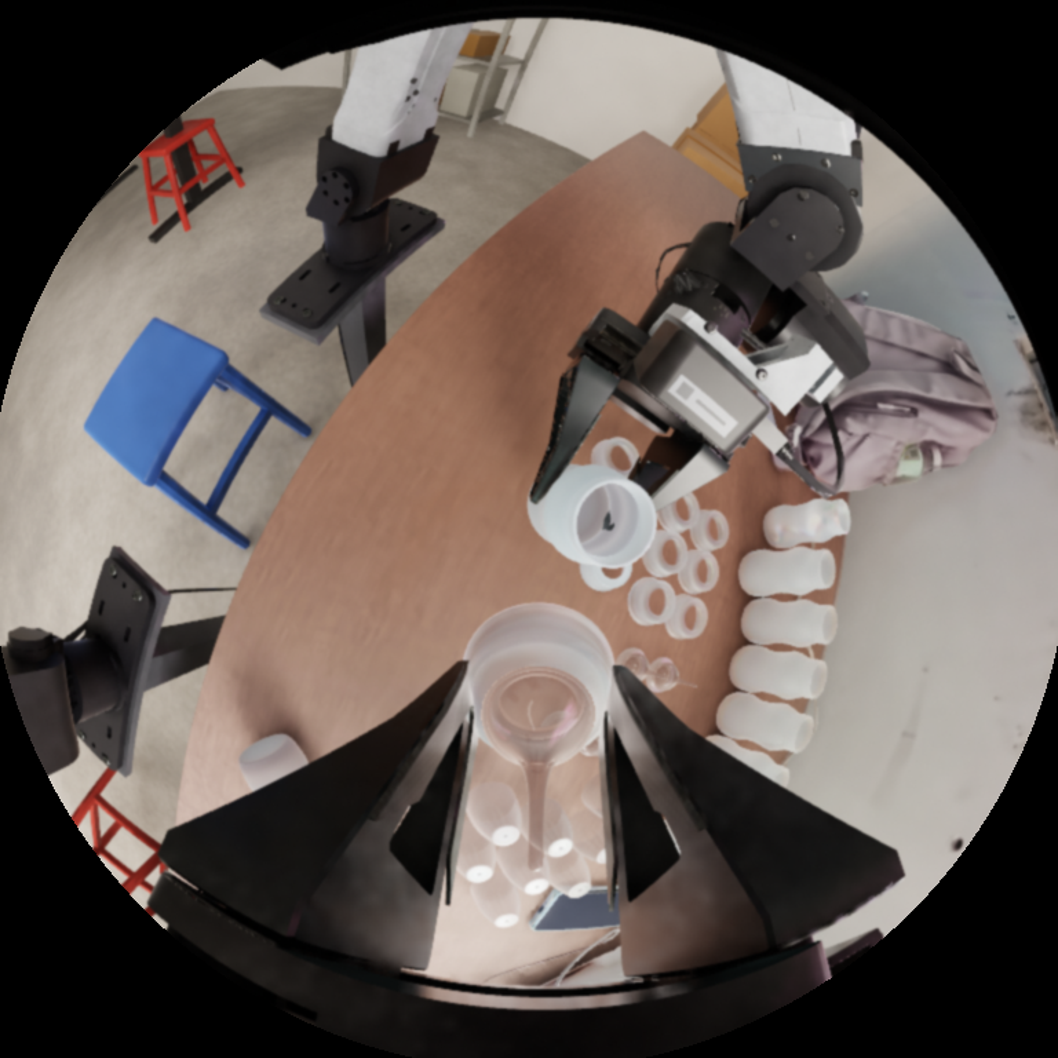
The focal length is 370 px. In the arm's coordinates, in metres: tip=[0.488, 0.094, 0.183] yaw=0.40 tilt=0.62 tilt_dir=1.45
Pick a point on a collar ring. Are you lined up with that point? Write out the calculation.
Collar ring: pixel (689, 576)
Spot straight below the gripper: (453, 616)
Gap right in the picture ≈ 0.211 m
Gap up in the picture ≈ 0.036 m
Picture right, in the arm's axes = (cos(yaw), sin(yaw)) = (cos(0.40), sin(0.40)) = (0.921, 0.389)
Picture up, in the arm's axes = (-sin(yaw), cos(yaw)) = (-0.389, 0.921)
Move = gap right × picture right + gap up × picture up = 0.211 × (0.921, 0.389) + 0.036 × (-0.389, 0.921) = (0.180, 0.115) m
Goal = tip + move = (0.488, 0.094) + (0.180, 0.115) = (0.668, 0.209) m
Length of the move = √(0.180² + 0.115²) = 0.214 m
Lined up (within 0.02 m)? 0.214 ≥ 0.02, so no
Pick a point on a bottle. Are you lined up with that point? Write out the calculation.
Bottle: pixel (555, 522)
Spot straight below the gripper: (453, 616)
Gap right in the picture ≈ 0.028 m
Gap up in the picture ≈ 0.054 m
Picture right, in the arm's axes = (cos(yaw), sin(yaw)) = (cos(0.40), sin(0.40)) = (0.921, 0.389)
Picture up, in the arm's axes = (-sin(yaw), cos(yaw)) = (-0.389, 0.921)
Move = gap right × picture right + gap up × picture up = 0.028 × (0.921, 0.389) + 0.054 × (-0.389, 0.921) = (0.005, 0.061) m
Goal = tip + move = (0.488, 0.094) + (0.005, 0.061) = (0.493, 0.155) m
Length of the move = √(0.005² + 0.061²) = 0.061 m
Lined up (within 0.02 m)? 0.061 ≥ 0.02, so no
